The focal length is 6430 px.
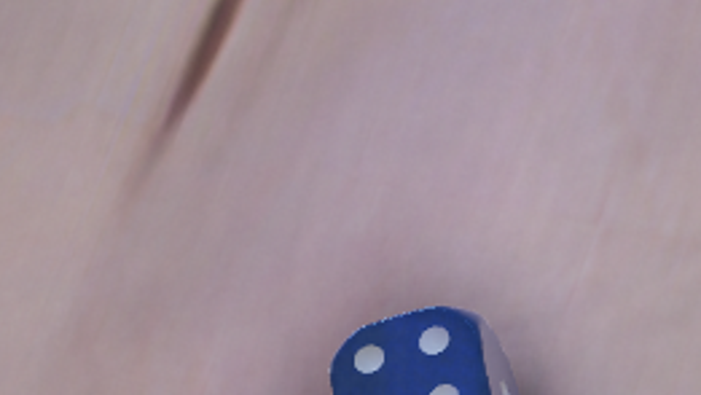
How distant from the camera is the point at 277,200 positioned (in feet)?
1.915

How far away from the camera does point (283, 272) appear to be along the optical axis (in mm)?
580

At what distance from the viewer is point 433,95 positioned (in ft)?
1.917

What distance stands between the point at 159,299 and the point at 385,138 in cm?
2.5

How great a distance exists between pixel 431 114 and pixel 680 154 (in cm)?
2.5

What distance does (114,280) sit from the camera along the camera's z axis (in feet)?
1.919

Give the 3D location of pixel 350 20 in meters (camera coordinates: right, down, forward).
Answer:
(0.000, -0.016, 0.591)

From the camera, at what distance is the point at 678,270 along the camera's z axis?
56.7cm

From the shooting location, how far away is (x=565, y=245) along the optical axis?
22.50 inches

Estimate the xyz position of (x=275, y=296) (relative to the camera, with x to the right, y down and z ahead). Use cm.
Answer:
(-0.7, 0.9, 57.9)

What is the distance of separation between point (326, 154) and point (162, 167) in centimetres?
1.6

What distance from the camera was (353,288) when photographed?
57.6cm

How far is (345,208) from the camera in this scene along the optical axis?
581 millimetres

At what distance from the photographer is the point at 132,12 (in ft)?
1.968

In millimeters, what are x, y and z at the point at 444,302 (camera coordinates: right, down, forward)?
(8, 9, 573)
